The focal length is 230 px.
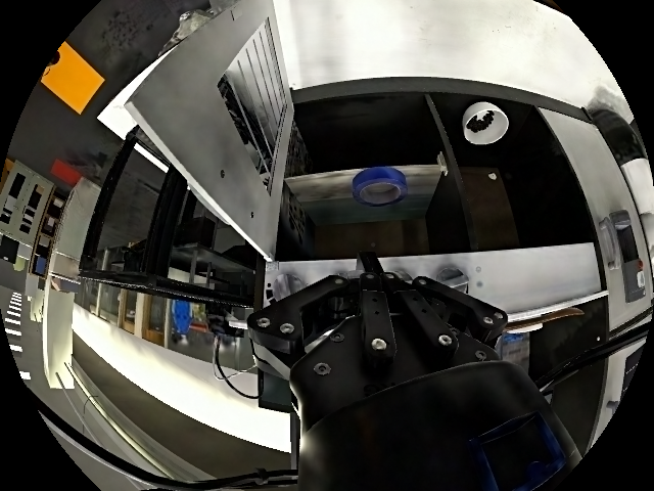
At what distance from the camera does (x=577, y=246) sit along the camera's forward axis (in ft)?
0.725

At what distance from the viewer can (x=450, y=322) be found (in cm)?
11.2

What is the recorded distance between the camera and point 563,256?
226 mm

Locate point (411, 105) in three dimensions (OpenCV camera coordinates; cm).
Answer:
(18.3, -30.4, 41.2)

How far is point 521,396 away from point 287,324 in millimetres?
78

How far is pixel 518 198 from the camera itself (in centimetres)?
47.2

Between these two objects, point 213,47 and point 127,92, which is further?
point 127,92

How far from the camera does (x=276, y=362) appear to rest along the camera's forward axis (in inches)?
3.10

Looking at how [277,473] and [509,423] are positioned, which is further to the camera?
[277,473]

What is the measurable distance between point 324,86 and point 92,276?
26.64 inches

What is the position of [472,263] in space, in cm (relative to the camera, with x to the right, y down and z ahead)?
(19.5, 2.4, 26.5)

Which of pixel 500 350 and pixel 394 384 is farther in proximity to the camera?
pixel 500 350

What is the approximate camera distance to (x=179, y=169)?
119mm

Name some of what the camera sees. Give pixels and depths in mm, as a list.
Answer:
- toy oven door (239, 120): 191 mm
- blue tape roll (369, 197): 442 mm
- white bowl (484, 137): 423 mm
- brown spoon (570, 311): 183 mm
- toy fridge door (551, 118): 290 mm

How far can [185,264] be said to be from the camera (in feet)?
1.635

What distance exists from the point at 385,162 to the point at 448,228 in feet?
1.057

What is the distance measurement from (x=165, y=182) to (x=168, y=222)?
68 millimetres

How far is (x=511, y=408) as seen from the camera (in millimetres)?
24
